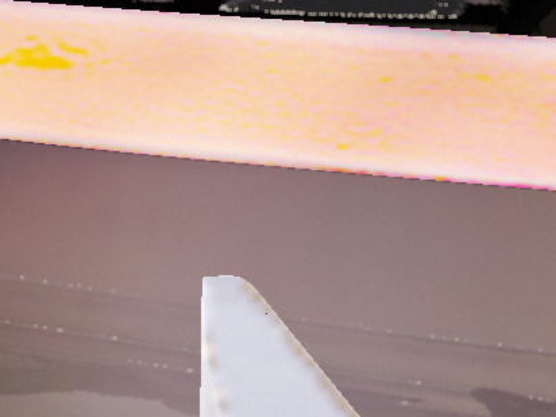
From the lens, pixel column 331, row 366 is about 257 millimeters away.
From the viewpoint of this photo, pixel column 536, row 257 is 253 millimeters away.
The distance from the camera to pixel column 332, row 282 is 260 millimeters.
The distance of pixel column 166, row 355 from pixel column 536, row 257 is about 60 millimeters.
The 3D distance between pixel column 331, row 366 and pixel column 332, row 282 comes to 13 millimeters.
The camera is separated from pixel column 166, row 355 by 264 millimeters.
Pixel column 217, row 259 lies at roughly 266 millimeters from the camera.
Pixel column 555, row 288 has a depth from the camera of 251 millimeters.
